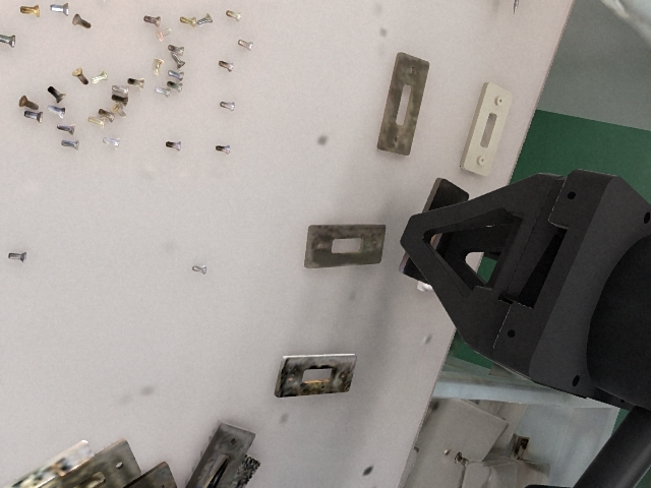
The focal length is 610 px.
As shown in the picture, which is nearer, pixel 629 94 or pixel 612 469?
pixel 612 469

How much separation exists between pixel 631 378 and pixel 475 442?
905 millimetres

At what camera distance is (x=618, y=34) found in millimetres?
807

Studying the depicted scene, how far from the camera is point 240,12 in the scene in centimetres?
23.2

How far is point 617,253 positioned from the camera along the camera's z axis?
19.0cm

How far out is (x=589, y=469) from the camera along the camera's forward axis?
0.20 metres

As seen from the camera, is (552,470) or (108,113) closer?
(108,113)

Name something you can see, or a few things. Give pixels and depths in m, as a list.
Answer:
- off-white clasp plate (498, 97): 0.326 m
- loose back plate (386, 141): 0.292 m

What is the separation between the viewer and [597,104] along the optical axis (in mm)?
1166

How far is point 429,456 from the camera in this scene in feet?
3.33

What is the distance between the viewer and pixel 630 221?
18.9cm

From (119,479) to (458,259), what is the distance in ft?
0.57

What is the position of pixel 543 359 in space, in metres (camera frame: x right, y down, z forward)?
(0.064, 0.034, 0.180)

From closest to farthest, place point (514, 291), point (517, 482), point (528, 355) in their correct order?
point (528, 355) → point (514, 291) → point (517, 482)

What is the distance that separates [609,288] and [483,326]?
0.04 metres

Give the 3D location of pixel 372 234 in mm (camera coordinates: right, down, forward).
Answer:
(23, -5, 301)

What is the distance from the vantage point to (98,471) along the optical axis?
0.25 meters

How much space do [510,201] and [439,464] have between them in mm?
899
